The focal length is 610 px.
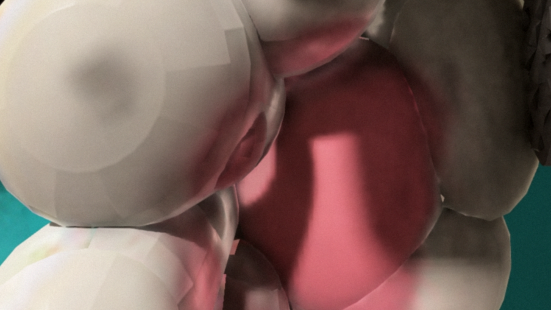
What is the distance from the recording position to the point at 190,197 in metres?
0.07

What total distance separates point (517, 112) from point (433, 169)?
15mm

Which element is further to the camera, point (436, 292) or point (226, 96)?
point (436, 292)

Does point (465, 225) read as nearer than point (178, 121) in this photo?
No

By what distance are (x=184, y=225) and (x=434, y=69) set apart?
0.141 feet

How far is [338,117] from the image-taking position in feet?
0.29

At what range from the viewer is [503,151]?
0.09 metres

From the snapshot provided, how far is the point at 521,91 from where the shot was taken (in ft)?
0.30

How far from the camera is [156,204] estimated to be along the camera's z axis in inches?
2.64

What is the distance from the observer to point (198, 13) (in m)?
0.06

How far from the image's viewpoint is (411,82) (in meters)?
0.09

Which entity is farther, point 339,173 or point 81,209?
point 339,173

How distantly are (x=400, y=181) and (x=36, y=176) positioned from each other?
0.169 ft

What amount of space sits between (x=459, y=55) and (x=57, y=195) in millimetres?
59

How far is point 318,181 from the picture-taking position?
9.1cm

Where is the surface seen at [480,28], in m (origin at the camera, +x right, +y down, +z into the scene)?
(0.031, -0.019, 0.089)

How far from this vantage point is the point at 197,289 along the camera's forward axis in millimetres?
73

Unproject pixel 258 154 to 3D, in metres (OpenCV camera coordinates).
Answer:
(-0.002, 0.000, 0.075)

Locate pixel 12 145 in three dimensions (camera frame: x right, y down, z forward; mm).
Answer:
(-25, -1, 60)
